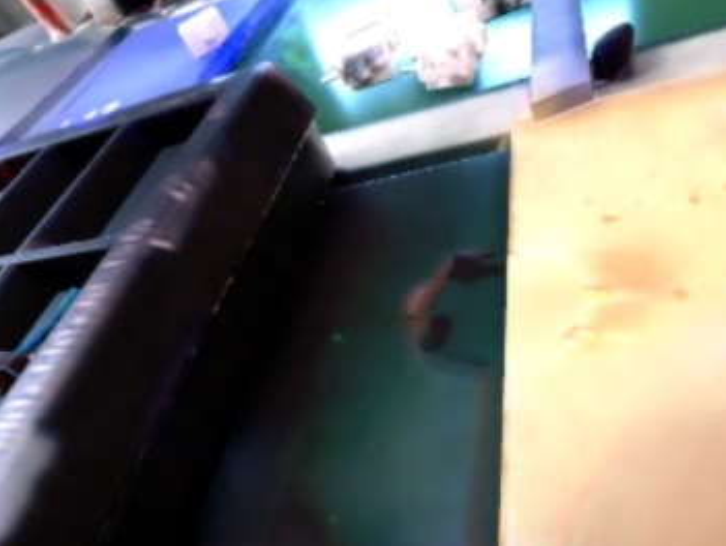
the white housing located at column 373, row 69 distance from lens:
15.8 inches
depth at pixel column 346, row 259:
10.7 inches
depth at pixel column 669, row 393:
5.7 inches
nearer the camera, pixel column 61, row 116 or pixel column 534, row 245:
pixel column 534, row 245
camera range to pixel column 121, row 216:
11.6 inches
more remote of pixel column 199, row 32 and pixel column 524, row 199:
pixel column 199, row 32
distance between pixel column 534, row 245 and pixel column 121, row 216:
8.4 inches
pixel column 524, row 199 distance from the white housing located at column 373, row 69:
8.0 inches
